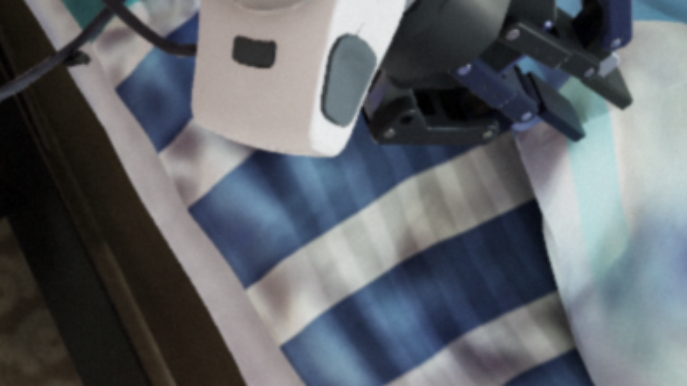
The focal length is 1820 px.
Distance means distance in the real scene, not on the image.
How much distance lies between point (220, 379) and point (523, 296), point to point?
118.1 cm.

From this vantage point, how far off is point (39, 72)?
77.6 cm.

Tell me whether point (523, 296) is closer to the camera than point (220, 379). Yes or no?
Yes.

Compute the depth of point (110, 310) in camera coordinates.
193.3 cm.

